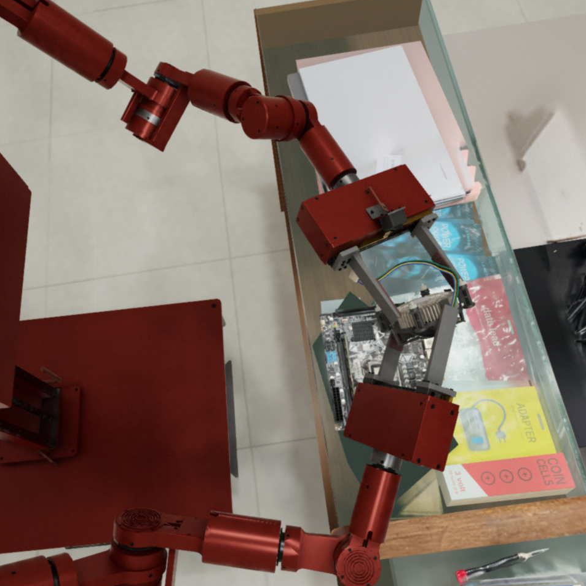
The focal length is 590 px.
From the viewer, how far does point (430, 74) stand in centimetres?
111.8

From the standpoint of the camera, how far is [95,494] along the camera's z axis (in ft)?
4.414

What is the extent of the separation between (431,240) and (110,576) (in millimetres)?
555

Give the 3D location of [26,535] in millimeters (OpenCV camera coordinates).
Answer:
(-603, 549, 1317)

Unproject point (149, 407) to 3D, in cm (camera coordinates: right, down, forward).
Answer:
(-34.8, 27.9, 141.9)

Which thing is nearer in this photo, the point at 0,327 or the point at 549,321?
the point at 0,327

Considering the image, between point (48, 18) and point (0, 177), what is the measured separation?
24.1 cm

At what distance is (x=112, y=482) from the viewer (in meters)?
1.354

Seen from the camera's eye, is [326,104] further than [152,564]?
Yes

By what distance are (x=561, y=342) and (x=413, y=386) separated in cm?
31.9

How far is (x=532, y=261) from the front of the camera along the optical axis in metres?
1.076

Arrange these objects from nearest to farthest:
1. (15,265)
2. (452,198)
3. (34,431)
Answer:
1. (15,265)
2. (452,198)
3. (34,431)

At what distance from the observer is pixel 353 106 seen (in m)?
1.059

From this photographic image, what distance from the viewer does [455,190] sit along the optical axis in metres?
0.978

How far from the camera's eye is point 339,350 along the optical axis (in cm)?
90.3

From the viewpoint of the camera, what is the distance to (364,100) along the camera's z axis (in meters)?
1.063

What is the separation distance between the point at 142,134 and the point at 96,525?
0.895 metres
